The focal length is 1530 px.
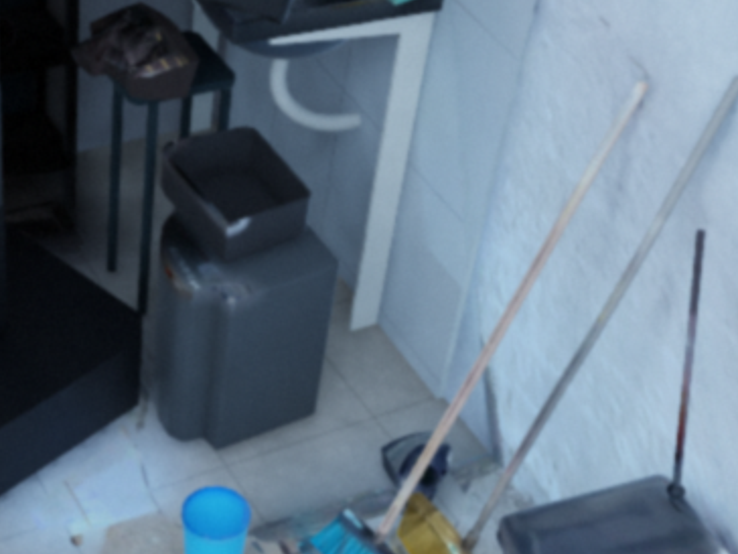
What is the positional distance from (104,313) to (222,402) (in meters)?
0.353

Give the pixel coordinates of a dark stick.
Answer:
(678, 490)

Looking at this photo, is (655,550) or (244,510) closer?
(655,550)

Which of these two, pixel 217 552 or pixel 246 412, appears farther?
pixel 246 412

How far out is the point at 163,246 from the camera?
339.2 cm

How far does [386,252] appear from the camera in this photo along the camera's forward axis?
3.870 meters

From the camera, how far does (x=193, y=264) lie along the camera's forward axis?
3.355 meters

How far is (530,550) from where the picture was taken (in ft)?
9.201

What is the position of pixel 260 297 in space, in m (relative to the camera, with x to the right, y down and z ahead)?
(-0.237, 0.044, 3.329)

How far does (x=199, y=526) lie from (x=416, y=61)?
1.158 meters

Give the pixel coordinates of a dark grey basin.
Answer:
(215, 179)

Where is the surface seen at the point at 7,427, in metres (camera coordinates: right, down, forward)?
(-0.773, 0.320, 3.236)

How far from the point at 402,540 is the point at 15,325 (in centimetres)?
100.8

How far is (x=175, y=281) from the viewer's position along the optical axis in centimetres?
331.5

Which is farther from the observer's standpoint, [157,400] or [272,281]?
[157,400]

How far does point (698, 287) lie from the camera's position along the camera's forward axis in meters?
2.811

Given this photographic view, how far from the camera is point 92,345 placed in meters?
3.457

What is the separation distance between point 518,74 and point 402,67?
1.145 feet

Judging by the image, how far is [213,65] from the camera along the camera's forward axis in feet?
11.862

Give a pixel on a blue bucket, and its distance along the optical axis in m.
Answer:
[215, 522], 3.307 m
